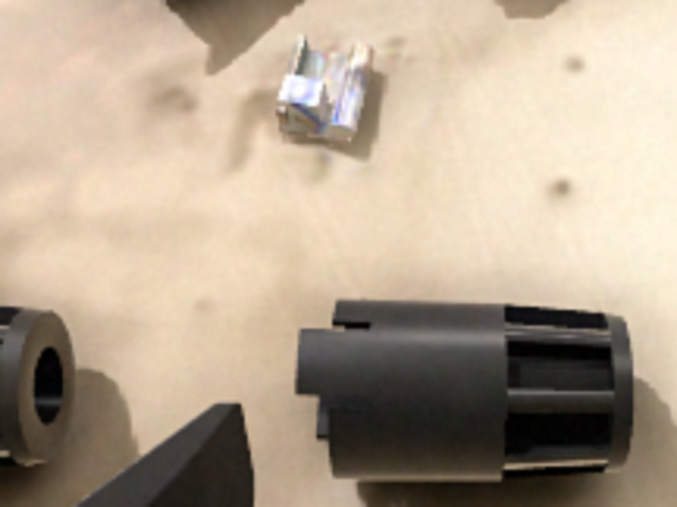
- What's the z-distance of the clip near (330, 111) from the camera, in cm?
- 16.6 cm
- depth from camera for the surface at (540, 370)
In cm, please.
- 12.4 cm
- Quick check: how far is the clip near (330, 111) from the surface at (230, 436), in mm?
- 72 mm
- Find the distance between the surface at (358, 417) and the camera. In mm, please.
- 122 mm
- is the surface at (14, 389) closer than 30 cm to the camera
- Yes
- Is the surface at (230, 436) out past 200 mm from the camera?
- No
